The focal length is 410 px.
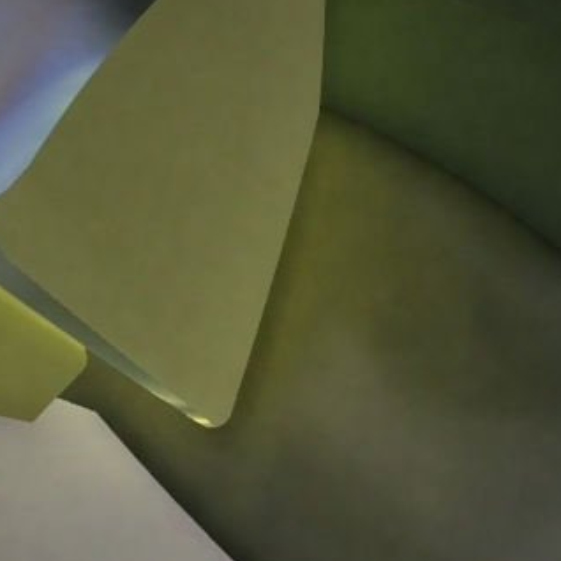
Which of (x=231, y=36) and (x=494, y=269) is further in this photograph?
(x=494, y=269)

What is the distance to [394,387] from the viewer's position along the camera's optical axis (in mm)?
131

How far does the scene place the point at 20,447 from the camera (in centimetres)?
5.4

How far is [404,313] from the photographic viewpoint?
14.3 centimetres

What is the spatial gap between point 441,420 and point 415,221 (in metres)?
0.077

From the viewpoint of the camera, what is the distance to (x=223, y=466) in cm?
11.8

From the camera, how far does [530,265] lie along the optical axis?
0.155m

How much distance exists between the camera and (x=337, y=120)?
0.184 m

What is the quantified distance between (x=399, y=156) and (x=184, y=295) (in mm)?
154

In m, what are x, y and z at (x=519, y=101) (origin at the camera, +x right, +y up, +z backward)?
(0.088, 0.068, -0.125)

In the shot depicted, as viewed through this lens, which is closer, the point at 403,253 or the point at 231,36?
the point at 231,36

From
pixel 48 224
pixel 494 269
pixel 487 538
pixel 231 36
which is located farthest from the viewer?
pixel 494 269

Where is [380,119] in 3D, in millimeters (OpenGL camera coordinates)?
(47, 74, -175)

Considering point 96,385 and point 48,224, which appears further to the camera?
point 96,385

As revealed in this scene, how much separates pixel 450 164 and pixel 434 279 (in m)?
0.058

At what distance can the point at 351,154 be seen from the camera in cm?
17.5

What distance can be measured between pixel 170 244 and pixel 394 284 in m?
0.119

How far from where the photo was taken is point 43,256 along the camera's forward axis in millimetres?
23

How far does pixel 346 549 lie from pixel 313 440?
38mm

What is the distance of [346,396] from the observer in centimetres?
12.9

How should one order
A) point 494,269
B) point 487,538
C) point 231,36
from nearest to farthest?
1. point 231,36
2. point 487,538
3. point 494,269

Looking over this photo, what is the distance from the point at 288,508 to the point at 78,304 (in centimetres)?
11.0

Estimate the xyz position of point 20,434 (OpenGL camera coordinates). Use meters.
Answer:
(-0.045, -0.026, -0.058)
